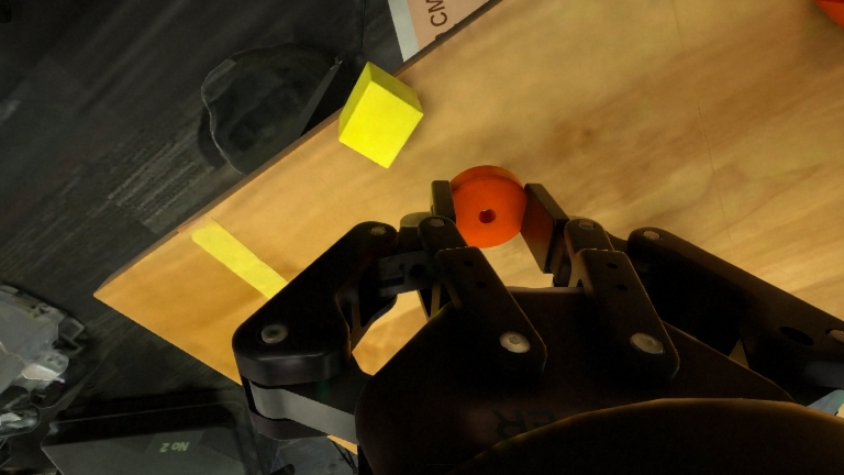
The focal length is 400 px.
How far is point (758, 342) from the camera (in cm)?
8.8
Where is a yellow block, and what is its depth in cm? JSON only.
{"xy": [389, 111], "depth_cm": 18.7}
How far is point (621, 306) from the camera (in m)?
0.09
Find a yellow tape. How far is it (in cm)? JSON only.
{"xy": [220, 244], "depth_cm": 26.7}
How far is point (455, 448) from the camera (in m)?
0.06
